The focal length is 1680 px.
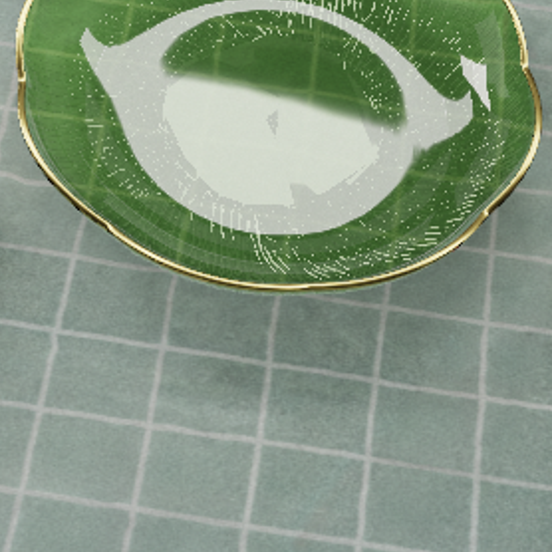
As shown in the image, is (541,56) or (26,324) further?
(541,56)

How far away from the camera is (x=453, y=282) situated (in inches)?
30.63

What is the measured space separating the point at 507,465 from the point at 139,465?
15.8 centimetres

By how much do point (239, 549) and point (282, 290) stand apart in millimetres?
111

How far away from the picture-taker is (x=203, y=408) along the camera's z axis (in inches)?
28.73

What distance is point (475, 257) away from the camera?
0.787 metres

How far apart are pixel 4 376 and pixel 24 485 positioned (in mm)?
54

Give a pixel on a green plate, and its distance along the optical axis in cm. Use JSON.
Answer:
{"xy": [400, 68], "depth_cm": 83.9}

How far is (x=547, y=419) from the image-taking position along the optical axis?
74.2 centimetres

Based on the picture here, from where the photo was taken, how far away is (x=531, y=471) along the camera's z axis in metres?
0.727

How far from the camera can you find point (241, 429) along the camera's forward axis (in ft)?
2.378

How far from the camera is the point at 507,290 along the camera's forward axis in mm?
778

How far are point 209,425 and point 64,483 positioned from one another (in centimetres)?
6.7

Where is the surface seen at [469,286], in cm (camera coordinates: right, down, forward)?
(8.9, 0.5, 77.8)

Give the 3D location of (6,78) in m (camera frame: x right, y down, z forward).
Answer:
(-0.131, -0.096, 0.818)

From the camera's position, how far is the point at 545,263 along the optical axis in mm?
789
